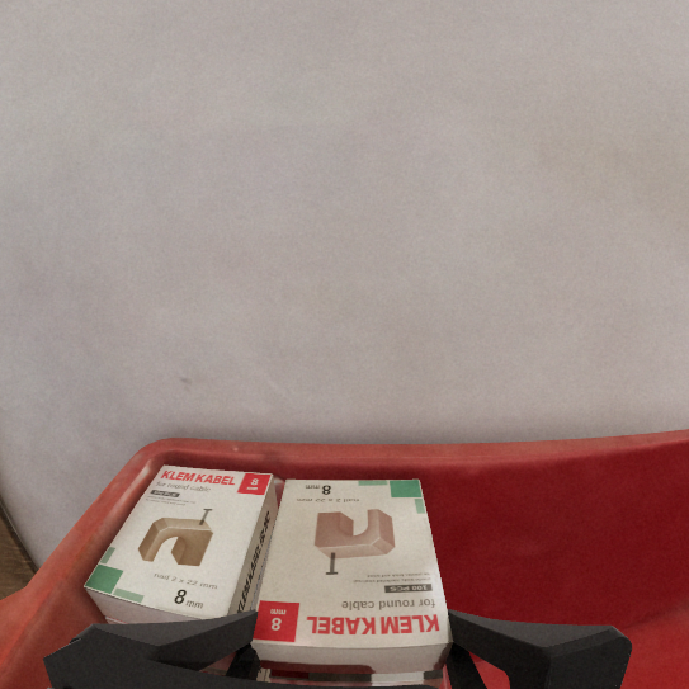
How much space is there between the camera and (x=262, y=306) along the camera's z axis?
0.639 feet

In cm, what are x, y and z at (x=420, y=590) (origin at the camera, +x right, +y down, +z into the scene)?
(2.6, 8.6, 11.8)

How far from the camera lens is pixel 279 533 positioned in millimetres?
148

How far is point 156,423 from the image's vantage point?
0.218 meters

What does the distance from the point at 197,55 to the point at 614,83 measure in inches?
8.86

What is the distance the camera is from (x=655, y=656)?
203 mm

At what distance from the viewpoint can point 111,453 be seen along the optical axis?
0.227 metres

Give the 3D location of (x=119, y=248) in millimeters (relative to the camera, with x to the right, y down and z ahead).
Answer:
(-122, -53, 187)

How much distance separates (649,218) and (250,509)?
0.263 metres

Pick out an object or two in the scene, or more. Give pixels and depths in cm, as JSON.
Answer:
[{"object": "small white box", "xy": [362, 537], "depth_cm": 14.5}]

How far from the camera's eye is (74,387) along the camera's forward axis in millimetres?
213

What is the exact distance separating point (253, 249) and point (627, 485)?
26.1cm

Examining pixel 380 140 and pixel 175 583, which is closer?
pixel 175 583

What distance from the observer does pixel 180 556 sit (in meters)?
0.138

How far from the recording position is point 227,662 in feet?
0.400

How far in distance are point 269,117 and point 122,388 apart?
17.3 cm

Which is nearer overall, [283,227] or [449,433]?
[283,227]

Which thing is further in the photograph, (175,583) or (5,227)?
(5,227)
